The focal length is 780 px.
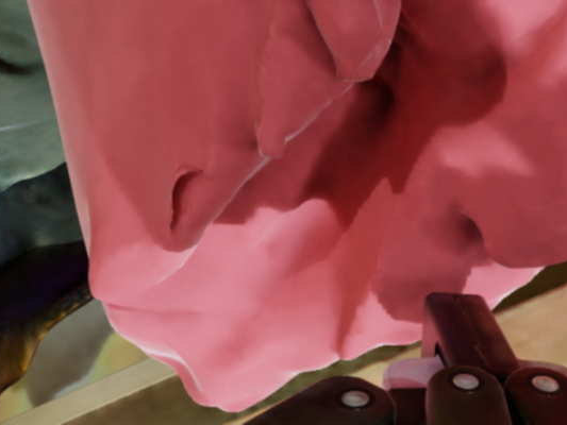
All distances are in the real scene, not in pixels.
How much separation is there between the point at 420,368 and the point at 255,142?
50 millimetres

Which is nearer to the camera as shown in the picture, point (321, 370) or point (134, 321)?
point (134, 321)

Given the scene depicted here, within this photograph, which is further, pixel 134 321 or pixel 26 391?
pixel 26 391

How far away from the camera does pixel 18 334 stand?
584mm

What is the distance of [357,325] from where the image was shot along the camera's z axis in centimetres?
18.3

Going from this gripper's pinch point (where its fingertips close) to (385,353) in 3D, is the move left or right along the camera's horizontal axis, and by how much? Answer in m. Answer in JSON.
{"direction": "right", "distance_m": 0.032}

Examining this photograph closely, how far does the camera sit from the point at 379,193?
6.82 inches

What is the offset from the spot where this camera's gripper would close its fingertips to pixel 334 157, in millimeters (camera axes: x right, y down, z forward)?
(-25, -40, 10)

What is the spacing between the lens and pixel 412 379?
13.5 centimetres

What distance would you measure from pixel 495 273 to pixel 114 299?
0.086m

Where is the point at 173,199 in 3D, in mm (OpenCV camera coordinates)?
(-22, -3, 155)

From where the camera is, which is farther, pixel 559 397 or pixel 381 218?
pixel 381 218

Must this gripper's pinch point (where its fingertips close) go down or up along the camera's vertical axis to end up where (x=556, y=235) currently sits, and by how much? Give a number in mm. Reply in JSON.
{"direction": "up", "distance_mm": 23}

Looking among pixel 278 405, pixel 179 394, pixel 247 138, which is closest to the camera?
pixel 278 405

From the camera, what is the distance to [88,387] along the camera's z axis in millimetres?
498

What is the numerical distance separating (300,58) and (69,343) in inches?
22.94

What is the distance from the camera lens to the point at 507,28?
0.143m

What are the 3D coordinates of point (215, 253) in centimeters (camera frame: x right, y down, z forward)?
(-1.6, 1.0, 18.6)

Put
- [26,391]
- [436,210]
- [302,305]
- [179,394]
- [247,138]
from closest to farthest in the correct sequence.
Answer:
[247,138]
[436,210]
[302,305]
[179,394]
[26,391]

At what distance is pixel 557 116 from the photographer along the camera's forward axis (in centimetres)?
14.1

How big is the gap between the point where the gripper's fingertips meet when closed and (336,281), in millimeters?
33

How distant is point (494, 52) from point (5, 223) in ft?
1.396

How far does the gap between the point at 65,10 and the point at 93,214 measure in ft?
0.180

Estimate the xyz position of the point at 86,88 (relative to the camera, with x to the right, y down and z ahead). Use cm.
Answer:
(-4.7, -3.0, 18.6)

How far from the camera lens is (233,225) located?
0.179 m

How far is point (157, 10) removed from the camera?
148 mm

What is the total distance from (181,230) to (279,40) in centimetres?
5.0
